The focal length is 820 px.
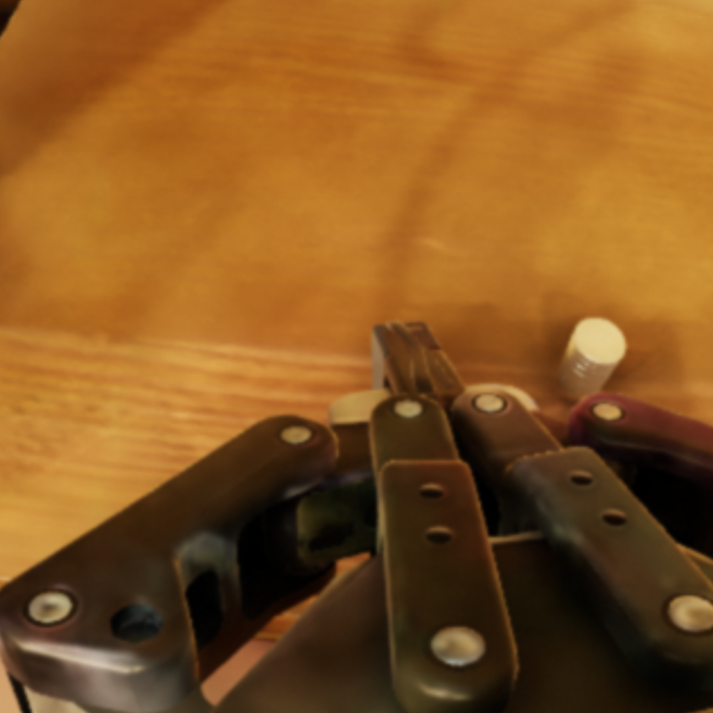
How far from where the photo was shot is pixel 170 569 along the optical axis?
0.302ft

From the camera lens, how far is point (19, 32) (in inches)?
9.67

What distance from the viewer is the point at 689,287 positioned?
202 millimetres

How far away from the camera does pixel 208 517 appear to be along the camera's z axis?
0.102 meters

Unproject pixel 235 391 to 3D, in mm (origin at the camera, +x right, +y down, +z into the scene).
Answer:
(-26, 8, 177)

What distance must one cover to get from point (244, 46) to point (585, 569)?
0.205 meters

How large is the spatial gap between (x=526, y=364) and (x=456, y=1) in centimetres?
14.6

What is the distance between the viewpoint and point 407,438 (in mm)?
120

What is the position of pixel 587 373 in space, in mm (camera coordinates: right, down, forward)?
(50, 4, 173)

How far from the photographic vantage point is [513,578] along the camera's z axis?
0.094 meters

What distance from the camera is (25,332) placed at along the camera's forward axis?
0.182m

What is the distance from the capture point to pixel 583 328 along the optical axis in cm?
17.3

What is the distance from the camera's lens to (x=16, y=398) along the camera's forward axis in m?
0.172

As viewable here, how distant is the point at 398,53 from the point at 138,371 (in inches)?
5.27

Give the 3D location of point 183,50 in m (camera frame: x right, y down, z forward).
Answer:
(-0.052, -0.096, 0.241)
